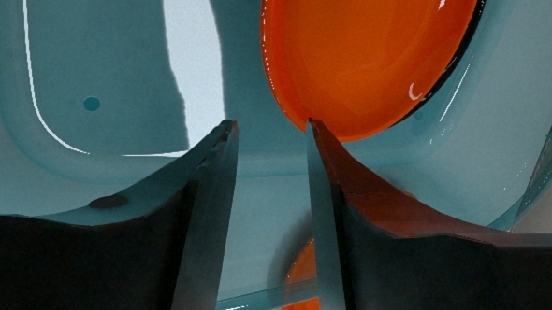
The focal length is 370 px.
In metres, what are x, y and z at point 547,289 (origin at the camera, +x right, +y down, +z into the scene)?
(0.016, 0.008, 0.023)

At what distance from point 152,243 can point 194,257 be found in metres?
0.024

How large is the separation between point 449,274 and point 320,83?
17.4 centimetres

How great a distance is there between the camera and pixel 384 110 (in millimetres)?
231

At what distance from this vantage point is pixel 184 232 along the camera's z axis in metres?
0.082

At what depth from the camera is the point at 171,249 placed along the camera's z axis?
79 millimetres

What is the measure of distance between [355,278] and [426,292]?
3.5 cm

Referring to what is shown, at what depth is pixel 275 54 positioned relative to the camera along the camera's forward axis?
0.536ft

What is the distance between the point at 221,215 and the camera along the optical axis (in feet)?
0.382

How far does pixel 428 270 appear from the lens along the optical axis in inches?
1.41

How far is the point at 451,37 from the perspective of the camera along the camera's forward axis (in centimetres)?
23.0

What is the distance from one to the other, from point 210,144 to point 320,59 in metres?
0.101

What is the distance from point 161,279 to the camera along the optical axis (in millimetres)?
74

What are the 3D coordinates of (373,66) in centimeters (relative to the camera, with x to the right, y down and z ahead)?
(5.6, -5.3, 21.5)

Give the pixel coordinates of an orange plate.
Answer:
[370, 12]
